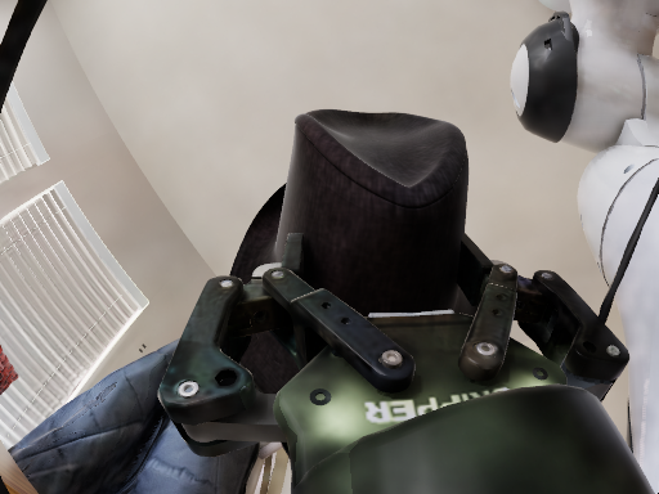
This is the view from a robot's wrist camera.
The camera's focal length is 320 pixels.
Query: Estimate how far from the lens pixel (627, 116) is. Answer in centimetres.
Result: 15.8cm
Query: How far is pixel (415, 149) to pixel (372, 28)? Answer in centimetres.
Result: 137.7cm
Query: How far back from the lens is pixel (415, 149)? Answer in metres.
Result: 0.172m
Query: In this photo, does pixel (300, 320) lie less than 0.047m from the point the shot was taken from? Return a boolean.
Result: false
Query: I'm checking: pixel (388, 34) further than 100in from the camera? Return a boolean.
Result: false
